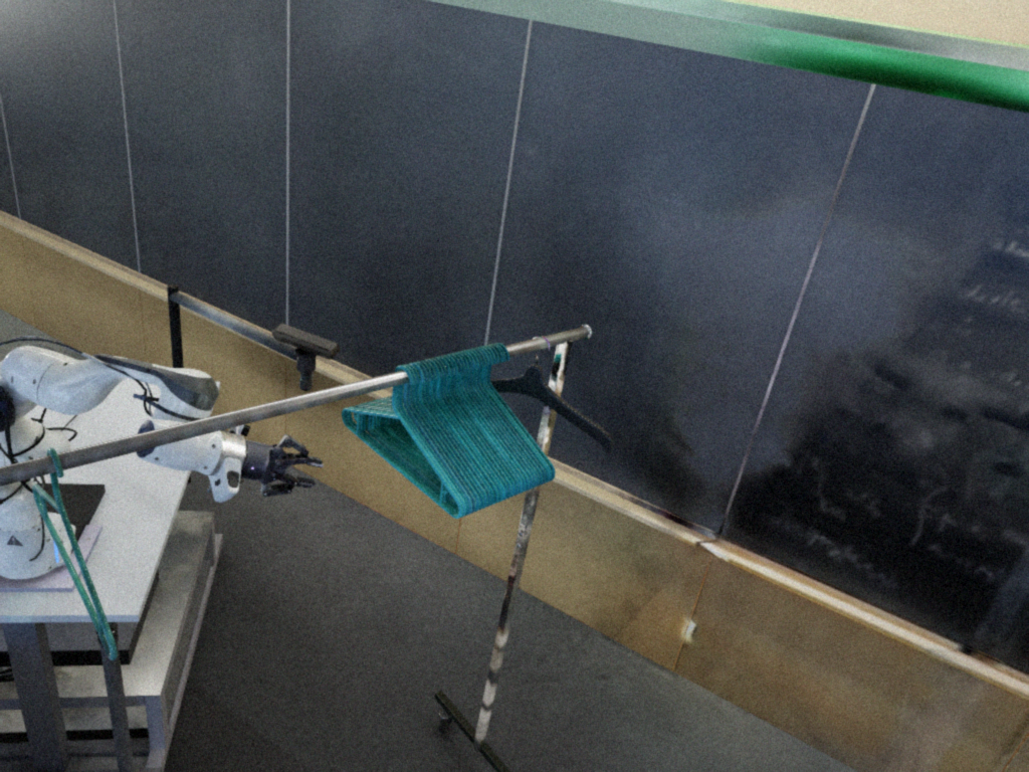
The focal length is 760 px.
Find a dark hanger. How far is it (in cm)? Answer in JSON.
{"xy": [529, 386], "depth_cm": 172.2}
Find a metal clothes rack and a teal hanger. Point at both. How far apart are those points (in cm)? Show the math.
Metal clothes rack: at (243, 416), depth ≈ 123.8 cm
Teal hanger: at (415, 481), depth ≈ 150.1 cm
Difference across the image ≈ 28.2 cm
Depth difference = 150.1 − 123.8 = 26.3 cm
Total distance = √(difference across the image² + depth difference²) = √(28.2² + 26.3²) = 38.6 cm
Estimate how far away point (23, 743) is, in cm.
226.8
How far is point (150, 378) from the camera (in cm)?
146.7
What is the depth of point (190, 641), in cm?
266.7
